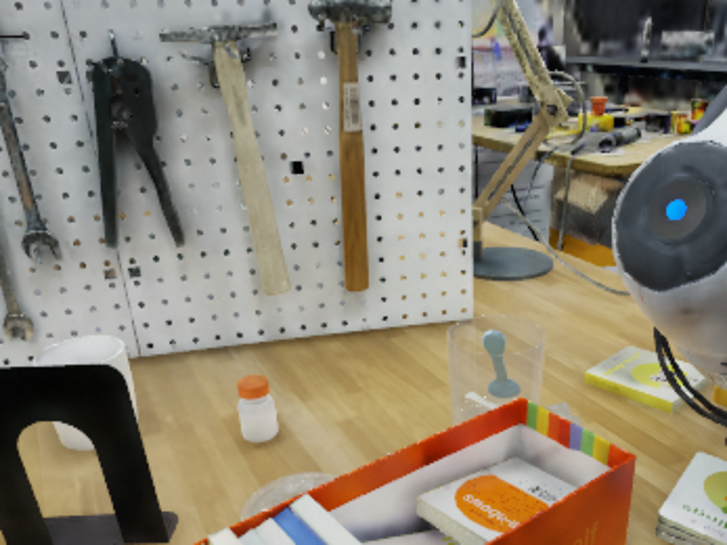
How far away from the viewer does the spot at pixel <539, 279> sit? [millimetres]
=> 1030 mm, roughly.
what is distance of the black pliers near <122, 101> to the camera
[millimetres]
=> 759 mm or so.
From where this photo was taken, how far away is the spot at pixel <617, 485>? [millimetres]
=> 423 mm or so.
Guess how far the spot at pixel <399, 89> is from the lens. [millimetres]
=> Around 807 mm.
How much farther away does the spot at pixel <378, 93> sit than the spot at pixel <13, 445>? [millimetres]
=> Something like 305 mm.
